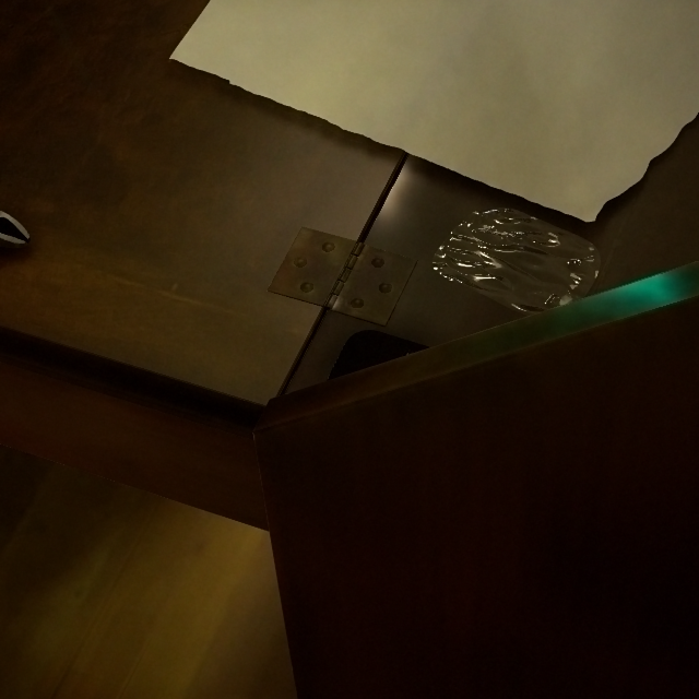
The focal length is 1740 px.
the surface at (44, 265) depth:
851 mm.
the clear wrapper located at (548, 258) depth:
828 mm.
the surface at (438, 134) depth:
876 mm.
